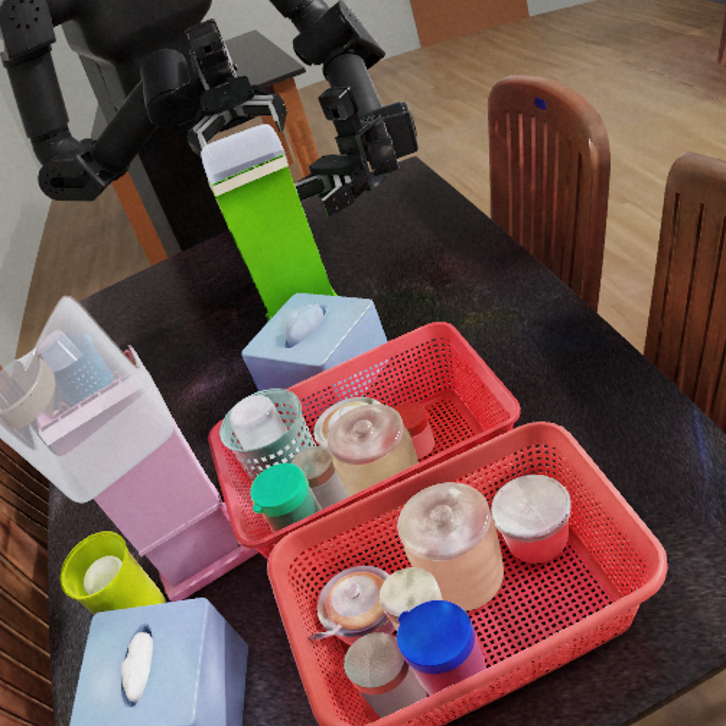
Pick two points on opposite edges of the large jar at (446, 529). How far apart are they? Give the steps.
Actual size ≈ 12.1 cm
Edges: (431, 486), (475, 608)
Size in pixels = √((475 - 431)² + (608 - 486)²) = 130 px
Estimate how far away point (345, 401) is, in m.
0.85
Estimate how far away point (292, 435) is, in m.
0.75
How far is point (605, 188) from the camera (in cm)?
105.1
